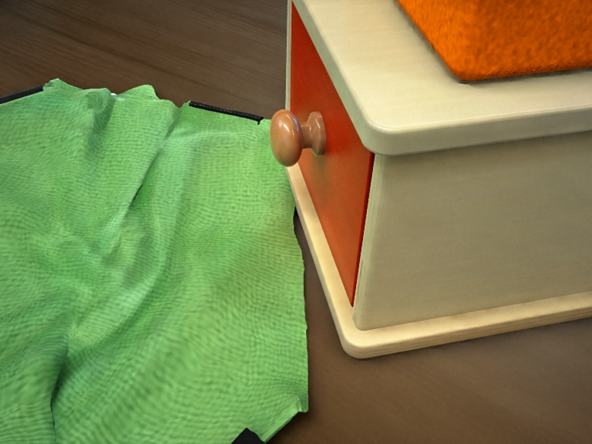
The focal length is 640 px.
Prompt: Between the point at <80, 202> and the point at <536, 200>, how far is it?
A) 20 centimeters
B) 12 centimeters
C) 7 centimeters
D) 4 centimeters
Response: A) 20 centimeters

Prompt: Between the point at <84, 433> and the point at <266, 273>, how far is it?
A) 10 centimeters
B) 15 centimeters
Response: A) 10 centimeters

Prompt: Between the point at <10, 79> and the point at <28, 114>, how far is it?
A) 3 centimeters
B) 5 centimeters
C) 1 centimeter
Response: B) 5 centimeters

